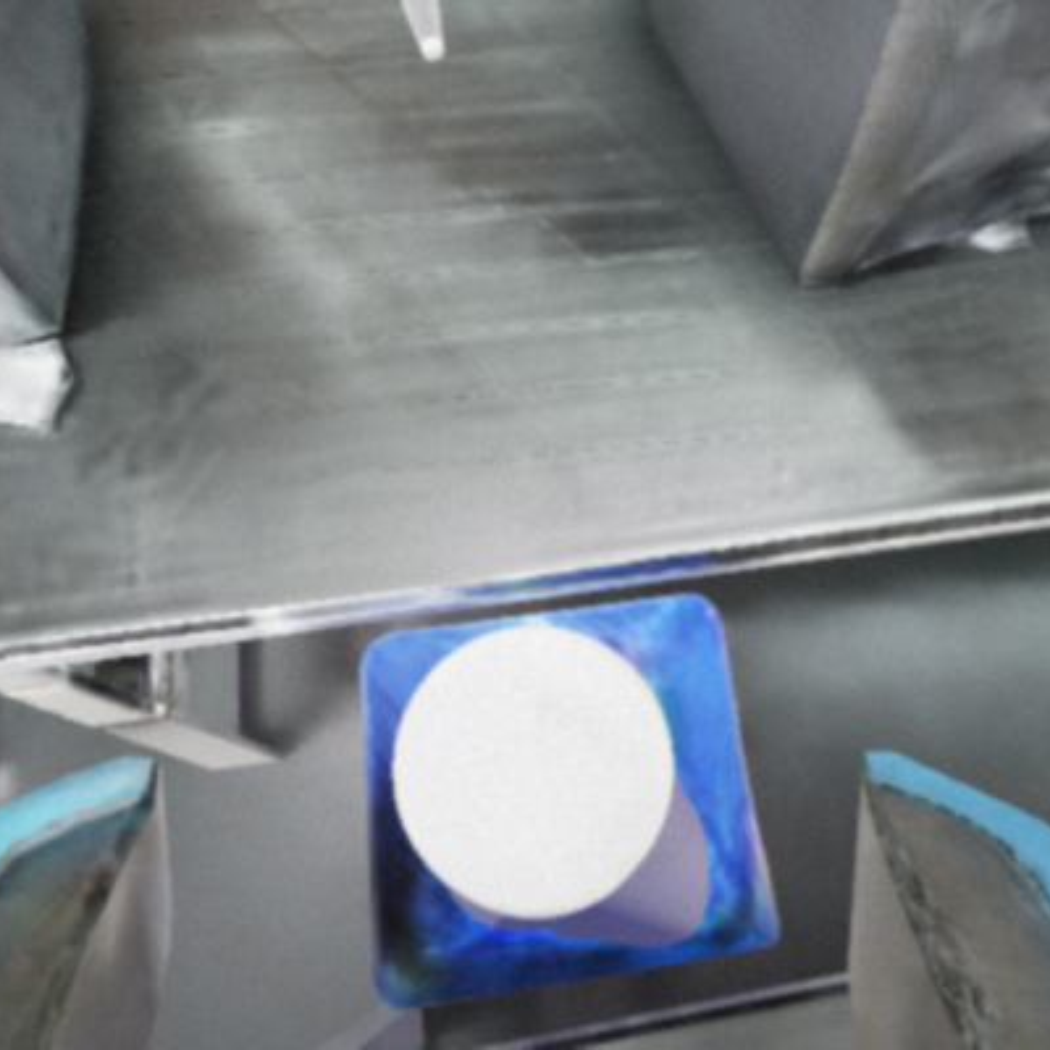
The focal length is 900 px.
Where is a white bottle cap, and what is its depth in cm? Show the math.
Position in the image: (581, 752)
Opposite edges: (433, 871), (634, 669)
Size in the image = sqrt((634 - 433)^2 + (871 - 669)^2) = 285 px
Real size: about 3.8 cm
Depth = focal length * real size / size in the image = 900 * 3.8 / 285 = 12.0 cm
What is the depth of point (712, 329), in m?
0.189
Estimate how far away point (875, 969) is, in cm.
8.6
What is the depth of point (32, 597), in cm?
16.7
